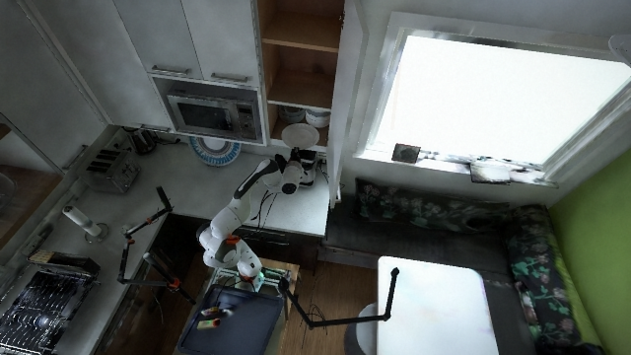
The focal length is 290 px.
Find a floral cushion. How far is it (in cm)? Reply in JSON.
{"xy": [465, 217], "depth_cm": 232.0}
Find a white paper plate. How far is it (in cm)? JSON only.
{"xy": [305, 132], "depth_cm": 173.5}
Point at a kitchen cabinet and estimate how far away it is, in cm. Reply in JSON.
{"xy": [164, 42], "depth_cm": 129.2}
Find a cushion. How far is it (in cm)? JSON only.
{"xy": [534, 285], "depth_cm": 205.4}
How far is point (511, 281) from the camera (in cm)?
222.6
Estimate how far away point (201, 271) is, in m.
2.655
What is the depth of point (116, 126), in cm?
227.6
